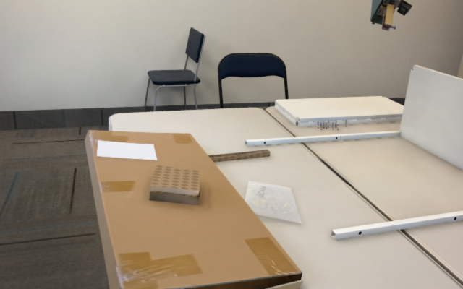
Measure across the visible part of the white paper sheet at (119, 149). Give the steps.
True size ≈ 14.5 cm
Opposite edges: (97, 148), (155, 152)
Size in the image = √((155 - 97)² + (152 - 148)²) = 58 px
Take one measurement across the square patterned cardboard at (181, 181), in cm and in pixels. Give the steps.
True size ≈ 9.9 cm
Opposite edges: (152, 178), (199, 183)
Size in the image = √((199 - 152)² + (183 - 178)²) = 47 px
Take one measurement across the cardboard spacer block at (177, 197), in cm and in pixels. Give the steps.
True size ≈ 10.0 cm
Opposite edges: (149, 197), (198, 198)
Size in the image = √((198 - 149)² + (198 - 197)²) = 49 px
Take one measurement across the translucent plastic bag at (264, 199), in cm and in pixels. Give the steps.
True size ≈ 12.0 cm
Opposite edges: (245, 196), (296, 205)
Size in the image = √((296 - 245)² + (205 - 196)²) = 52 px
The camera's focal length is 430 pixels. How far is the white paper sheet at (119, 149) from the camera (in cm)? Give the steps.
Depth = focal length × true size / size in the image = 430 × 14.5 / 58 = 107.5 cm
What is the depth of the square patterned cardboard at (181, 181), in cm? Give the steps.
Depth = focal length × true size / size in the image = 430 × 9.9 / 47 = 90.6 cm
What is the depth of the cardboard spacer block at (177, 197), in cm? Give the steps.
Depth = focal length × true size / size in the image = 430 × 10.0 / 49 = 87.8 cm
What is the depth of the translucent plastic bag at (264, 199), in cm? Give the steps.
Depth = focal length × true size / size in the image = 430 × 12.0 / 52 = 99.2 cm
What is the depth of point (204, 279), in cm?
67.0
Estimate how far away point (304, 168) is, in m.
1.203
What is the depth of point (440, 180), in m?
1.165
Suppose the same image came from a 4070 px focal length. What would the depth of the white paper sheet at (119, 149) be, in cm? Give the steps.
Depth = focal length × true size / size in the image = 4070 × 14.5 / 58 = 1017.5 cm
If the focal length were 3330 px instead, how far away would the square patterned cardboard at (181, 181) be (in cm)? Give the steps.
Depth = focal length × true size / size in the image = 3330 × 9.9 / 47 = 701.4 cm
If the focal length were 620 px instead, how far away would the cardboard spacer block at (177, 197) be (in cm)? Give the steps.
Depth = focal length × true size / size in the image = 620 × 10.0 / 49 = 126.5 cm
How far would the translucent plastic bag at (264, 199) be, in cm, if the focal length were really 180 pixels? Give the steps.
Depth = focal length × true size / size in the image = 180 × 12.0 / 52 = 41.5 cm
